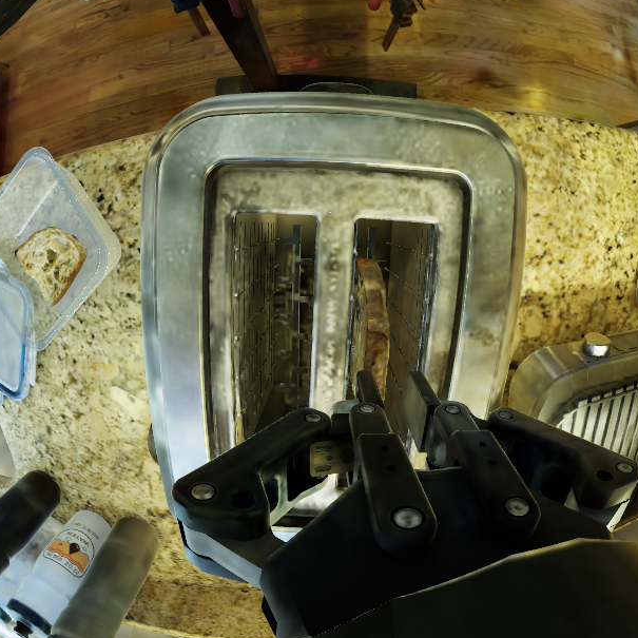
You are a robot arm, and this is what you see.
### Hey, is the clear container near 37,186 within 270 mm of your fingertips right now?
No

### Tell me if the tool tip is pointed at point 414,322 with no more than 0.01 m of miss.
No

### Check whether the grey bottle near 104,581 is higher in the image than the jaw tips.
No.

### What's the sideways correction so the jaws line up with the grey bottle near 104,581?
Roughly 28.6 cm to the left for the grey bottle near 104,581.

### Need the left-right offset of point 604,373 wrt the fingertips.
My estimate is 24.5 cm to the right.

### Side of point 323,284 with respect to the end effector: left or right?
Left, no doubt.

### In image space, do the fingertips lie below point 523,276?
Yes.

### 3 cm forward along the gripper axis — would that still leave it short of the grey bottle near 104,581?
Yes

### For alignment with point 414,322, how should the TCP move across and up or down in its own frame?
The alignment correction needed for point 414,322 in the gripper's own frame is 2.3 cm to the right and 1.9 cm up.

